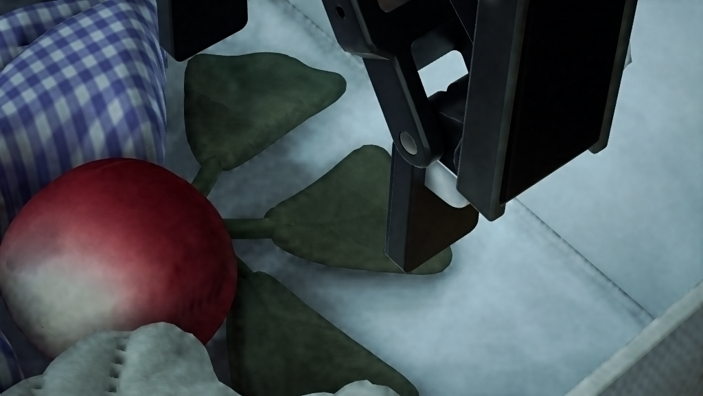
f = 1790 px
The range from the camera to the point at (x=292, y=254) is 64.9 cm.
The point at (x=565, y=80) has a depth from the camera of 32.1 cm.
The point at (x=329, y=182) is at a depth of 67.0 cm.
